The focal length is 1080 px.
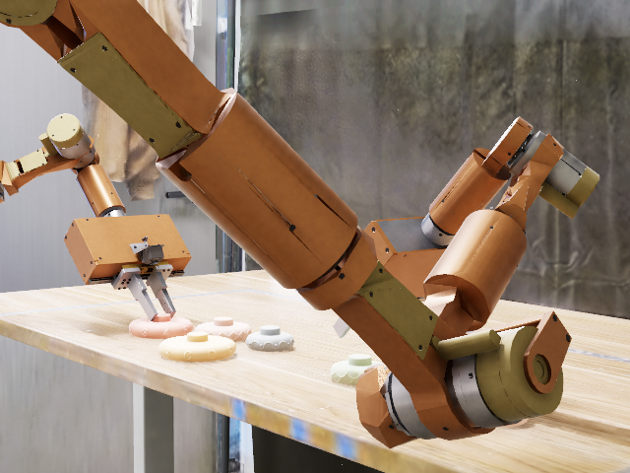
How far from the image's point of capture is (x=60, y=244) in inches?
126.33

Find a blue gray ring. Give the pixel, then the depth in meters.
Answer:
(278, 342), 1.354 meters

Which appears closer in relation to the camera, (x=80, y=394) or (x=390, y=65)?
(x=390, y=65)

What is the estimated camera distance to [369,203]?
6.654 ft

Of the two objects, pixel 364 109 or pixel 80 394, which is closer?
pixel 364 109

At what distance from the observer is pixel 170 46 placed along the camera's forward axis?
0.623 meters

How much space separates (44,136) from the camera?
5.007 feet

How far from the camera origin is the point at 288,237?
0.647 meters

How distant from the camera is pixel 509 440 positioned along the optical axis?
964 mm

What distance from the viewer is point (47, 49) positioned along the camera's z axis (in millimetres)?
610

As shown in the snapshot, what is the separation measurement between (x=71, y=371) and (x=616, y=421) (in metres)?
2.465

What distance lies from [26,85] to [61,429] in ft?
3.360

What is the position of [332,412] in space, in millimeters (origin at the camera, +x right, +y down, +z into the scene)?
(17, 173, 1061)

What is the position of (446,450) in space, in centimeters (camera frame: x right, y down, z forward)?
(11.4, 18.5, 93.3)

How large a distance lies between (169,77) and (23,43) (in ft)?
8.601

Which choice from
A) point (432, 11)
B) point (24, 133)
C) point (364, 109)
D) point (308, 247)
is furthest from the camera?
point (24, 133)

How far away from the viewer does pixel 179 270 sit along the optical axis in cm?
155.8

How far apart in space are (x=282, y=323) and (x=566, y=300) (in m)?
0.468
